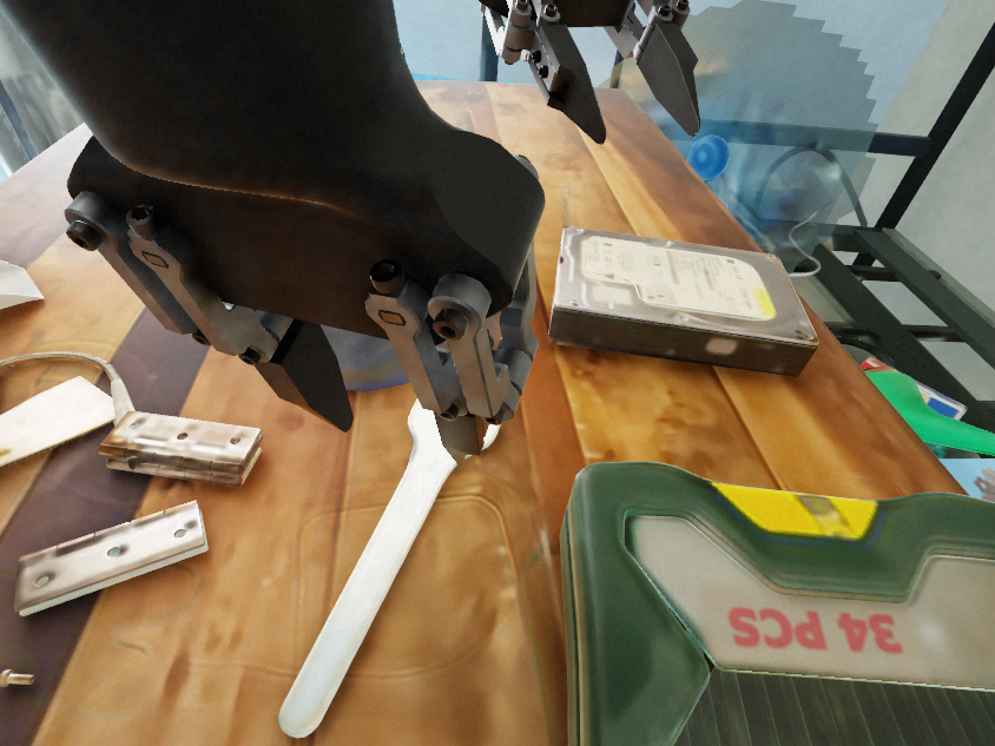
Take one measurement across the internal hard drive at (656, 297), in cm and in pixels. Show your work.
Real size ≈ 14.9 cm
Endpoints: (555, 284), (808, 318)
Size in the image = √((808 − 555)² + (318 − 284)²) = 255 px
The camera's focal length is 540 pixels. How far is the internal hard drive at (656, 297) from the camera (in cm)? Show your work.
Distance = focal length × real size ÷ size in the image = 540 × 14.9 ÷ 255 = 31.6 cm
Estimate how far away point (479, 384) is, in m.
0.111
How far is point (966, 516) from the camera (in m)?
0.204
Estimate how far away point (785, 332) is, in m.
0.304
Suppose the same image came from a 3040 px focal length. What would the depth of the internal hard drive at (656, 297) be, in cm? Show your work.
Distance = focal length × real size ÷ size in the image = 3040 × 14.9 ÷ 255 = 177.6 cm
